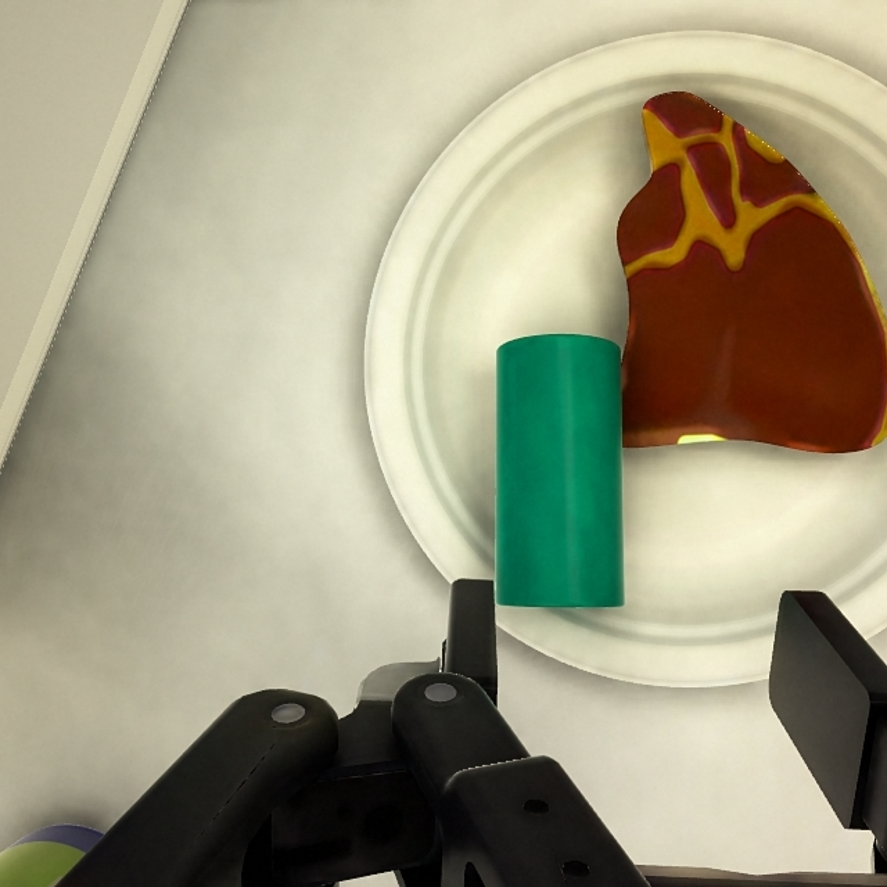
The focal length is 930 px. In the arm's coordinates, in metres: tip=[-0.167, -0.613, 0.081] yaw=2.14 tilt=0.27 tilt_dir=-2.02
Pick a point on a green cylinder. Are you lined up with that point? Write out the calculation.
Green cylinder: at (535, 520)
Where the gripper would land: (624, 584)
Gap right in the picture ≈ -0.019 m
Gap up in the picture ≈ 0.015 m
Picture right, in the arm's axes = (cos(yaw), sin(yaw)) = (cos(2.14), sin(2.14)) = (-0.539, 0.842)
Picture up, in the arm's axes = (-sin(yaw), cos(yaw)) = (-0.842, -0.539)
Move = gap right * picture right + gap up * picture up = -0.019 * (-0.539, 0.842) + 0.015 * (-0.842, -0.539) = (-0.002, -0.024) m
New position = tip + move = (-0.167, -0.613) + (-0.002, -0.024) = (-0.169, -0.637) m
Length of the move = sqrt((-0.002)^2 + (-0.024)^2) = 0.024 m
Lined up (within 0.02 m)? 0.024 >= 0.02, so no
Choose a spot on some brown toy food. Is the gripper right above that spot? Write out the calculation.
Brown toy food: at (765, 286)
Where the gripper would land: (624, 584)
Gap right in the picture ≈ 0.030 m
Gap up in the picture ≈ 0.069 m
Picture right, in the arm's axes = (cos(yaw), sin(yaw)) = (cos(2.14), sin(2.14)) = (-0.539, 0.842)
Picture up, in the arm's axes = (-sin(yaw), cos(yaw)) = (-0.842, -0.539)
Move = gap right * picture right + gap up * picture up = 0.030 * (-0.539, 0.842) + 0.069 * (-0.842, -0.539) = (-0.074, -0.012) m
New position = tip + move = (-0.167, -0.613) + (-0.074, -0.012) = (-0.241, -0.625) m
Length of the move = sqrt((-0.074)^2 + (-0.012)^2) = 0.075 m
Lined up (within 0.02 m)? 0.075 >= 0.02, so no
